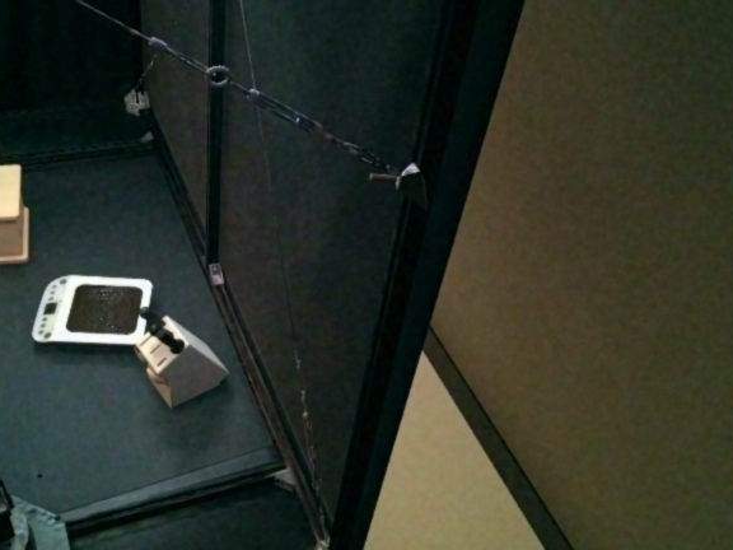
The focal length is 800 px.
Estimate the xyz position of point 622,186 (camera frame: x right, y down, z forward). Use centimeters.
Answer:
(49.3, -17.0, 156.0)

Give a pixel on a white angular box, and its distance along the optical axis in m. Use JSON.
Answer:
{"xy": [196, 369], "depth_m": 1.234}

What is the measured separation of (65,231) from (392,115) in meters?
0.993

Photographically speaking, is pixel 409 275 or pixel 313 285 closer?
pixel 409 275

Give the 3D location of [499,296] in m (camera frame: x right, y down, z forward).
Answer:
(0.335, 0.053, 2.032)

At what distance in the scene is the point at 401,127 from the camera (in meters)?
0.717

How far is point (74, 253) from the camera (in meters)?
1.477

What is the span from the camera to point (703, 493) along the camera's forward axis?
1.515 m

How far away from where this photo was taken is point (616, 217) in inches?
62.66

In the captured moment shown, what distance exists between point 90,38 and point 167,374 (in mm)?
883

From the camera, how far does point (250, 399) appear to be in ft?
4.256

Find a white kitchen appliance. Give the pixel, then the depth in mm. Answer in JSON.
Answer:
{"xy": [85, 306], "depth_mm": 1343}

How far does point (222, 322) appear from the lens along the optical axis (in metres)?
1.408

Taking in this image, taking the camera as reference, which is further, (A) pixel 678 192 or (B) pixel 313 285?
(A) pixel 678 192

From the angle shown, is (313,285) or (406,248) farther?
(313,285)

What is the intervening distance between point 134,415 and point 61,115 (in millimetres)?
853

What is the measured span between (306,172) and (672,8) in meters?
0.791

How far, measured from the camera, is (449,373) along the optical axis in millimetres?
2332

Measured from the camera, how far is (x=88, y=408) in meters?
1.238
